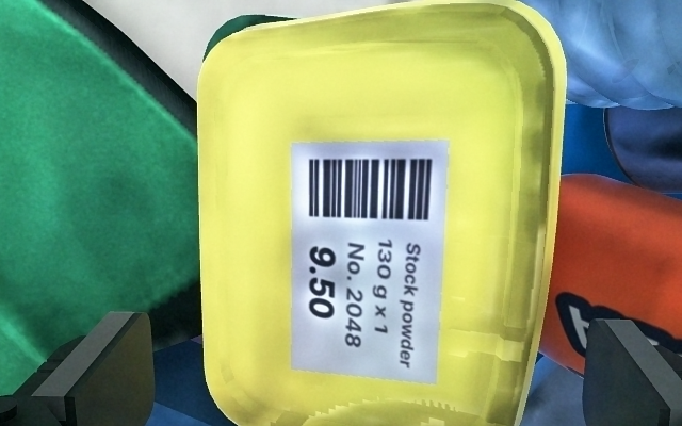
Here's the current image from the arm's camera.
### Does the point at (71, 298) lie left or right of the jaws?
left

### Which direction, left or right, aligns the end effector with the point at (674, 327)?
right

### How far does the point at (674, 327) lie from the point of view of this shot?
6.1 inches

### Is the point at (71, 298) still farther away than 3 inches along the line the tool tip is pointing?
no

